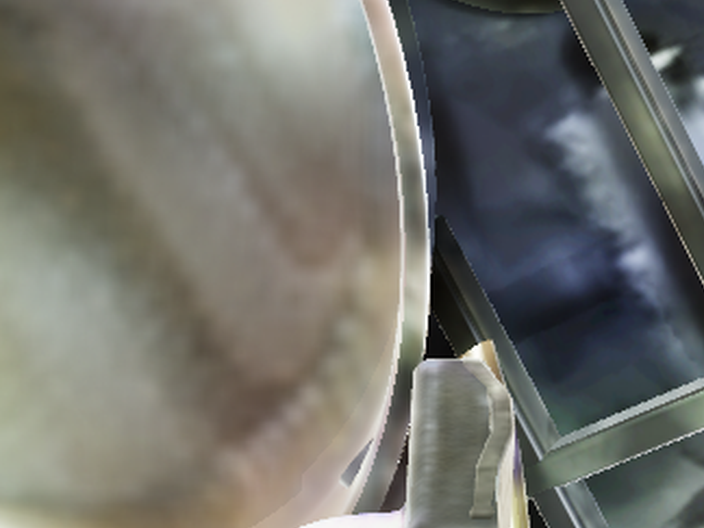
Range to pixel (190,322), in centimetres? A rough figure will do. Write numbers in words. Thirty-eight centimetres.
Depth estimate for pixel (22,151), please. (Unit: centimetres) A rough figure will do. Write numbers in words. Thirty-eight centimetres.
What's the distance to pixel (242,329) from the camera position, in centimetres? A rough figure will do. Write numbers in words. Thirty-seven centimetres.
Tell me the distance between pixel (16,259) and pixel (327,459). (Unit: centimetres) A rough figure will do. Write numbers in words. Nine centimetres.
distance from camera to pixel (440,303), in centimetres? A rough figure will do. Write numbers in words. Thirty-five centimetres.
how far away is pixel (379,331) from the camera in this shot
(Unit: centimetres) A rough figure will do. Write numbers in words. Thirty-five centimetres.
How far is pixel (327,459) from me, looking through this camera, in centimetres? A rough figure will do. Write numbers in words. Thirty-six centimetres.
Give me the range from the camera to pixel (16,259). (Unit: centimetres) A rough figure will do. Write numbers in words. Thirty-nine centimetres.
